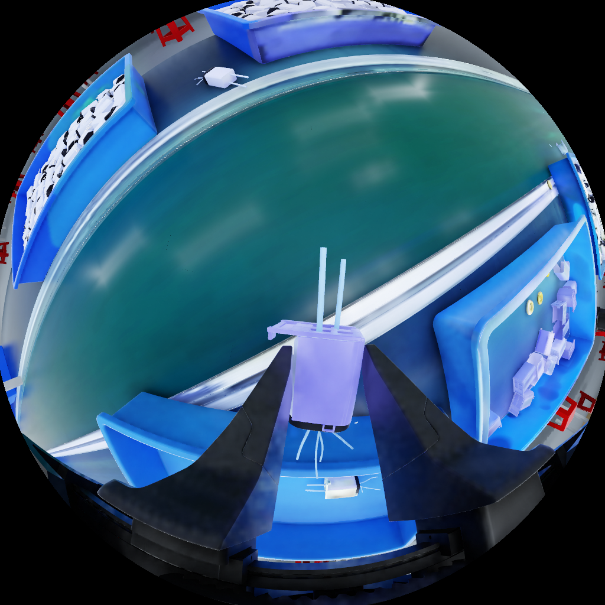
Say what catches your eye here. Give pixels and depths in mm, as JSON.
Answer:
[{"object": "white boxy component", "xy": [340, 488], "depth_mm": 195}, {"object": "housing", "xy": [526, 379], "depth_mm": 181}, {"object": "white electrical component", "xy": [220, 81], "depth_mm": 161}]

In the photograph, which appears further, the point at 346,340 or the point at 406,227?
the point at 406,227

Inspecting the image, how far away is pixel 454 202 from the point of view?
19.5 centimetres

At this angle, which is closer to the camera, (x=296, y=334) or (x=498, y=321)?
(x=296, y=334)

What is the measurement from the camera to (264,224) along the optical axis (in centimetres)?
20.1

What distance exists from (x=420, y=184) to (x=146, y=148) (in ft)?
1.188

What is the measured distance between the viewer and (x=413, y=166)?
0.629 ft

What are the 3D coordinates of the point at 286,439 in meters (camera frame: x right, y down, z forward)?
(-0.015, 0.130, 0.173)

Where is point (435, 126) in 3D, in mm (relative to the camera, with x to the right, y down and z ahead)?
(186, -247, 184)

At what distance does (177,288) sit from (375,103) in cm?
34.1

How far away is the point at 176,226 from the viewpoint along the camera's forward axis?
7.91 inches

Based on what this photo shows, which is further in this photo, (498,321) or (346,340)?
(498,321)

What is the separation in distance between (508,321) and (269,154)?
0.375m

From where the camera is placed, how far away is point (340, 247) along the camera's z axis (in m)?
0.202

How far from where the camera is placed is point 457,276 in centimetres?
19.8

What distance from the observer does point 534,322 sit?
0.199 m

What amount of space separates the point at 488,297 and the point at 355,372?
0.625ft

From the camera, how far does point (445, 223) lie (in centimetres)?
19.7
